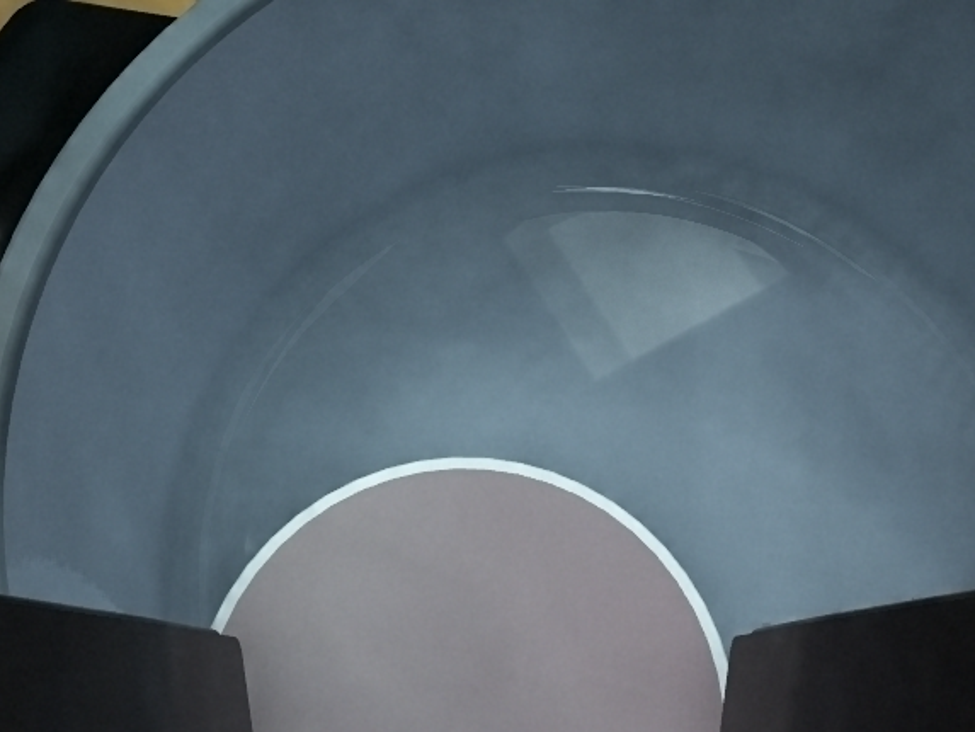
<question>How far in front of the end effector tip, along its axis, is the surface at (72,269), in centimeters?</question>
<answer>Only counting the approach direction, the surface at (72,269) is forward of the fingertip plane by 4.5 cm.</answer>
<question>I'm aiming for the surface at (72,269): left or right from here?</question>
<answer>Relative to the gripper, the surface at (72,269) is on the left.</answer>
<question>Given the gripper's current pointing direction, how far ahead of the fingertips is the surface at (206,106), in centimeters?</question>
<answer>Ignoring sideways offset, the surface at (206,106) is ahead of the fingertips along the tool axis by 6.2 cm.</answer>
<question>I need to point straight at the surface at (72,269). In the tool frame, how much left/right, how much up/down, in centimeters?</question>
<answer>Aligning the claw with the surface at (72,269) in the tool frame takes 4.0 cm left and 1.2 cm up.</answer>
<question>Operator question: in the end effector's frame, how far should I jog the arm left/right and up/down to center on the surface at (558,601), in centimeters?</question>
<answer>To center the surface at (558,601) on the tool axis, the gripper moves 0.7 cm right and 1.4 cm down.</answer>
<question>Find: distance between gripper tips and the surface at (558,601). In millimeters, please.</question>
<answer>The surface at (558,601) is located 32 mm from the end effector's fingertips.</answer>
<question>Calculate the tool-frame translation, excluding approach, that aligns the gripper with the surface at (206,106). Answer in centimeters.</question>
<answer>In the gripper frame, pointing the fingers straight at the surface at (206,106) calls for a shift of 2.9 cm left and 2.4 cm up.</answer>
